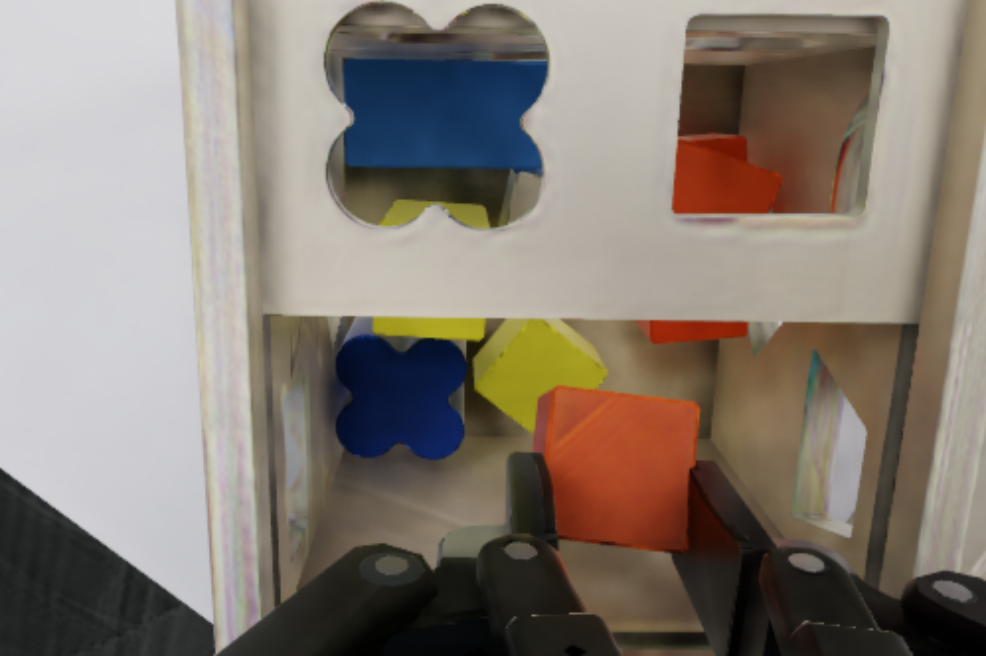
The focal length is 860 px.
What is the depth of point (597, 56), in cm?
14.6
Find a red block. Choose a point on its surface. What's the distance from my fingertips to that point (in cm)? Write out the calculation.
Where the fingertips would meet: pixel (606, 500), depth ≈ 16.9 cm
Red block: pixel (609, 459), depth ≈ 16.0 cm
Ahead = object depth − fingertip depth = 16.0 − 16.9 = -0.9 cm
Right of the fingertips ≈ -0.1 cm
Down from the fingertips ≈ -1.0 cm
Distance = √(ahead² + right² + down²) = √((-0.9)² + (-0.1)² + (-1.0)²) = 1.3 cm
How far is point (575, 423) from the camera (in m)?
0.161
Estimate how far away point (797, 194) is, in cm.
21.5
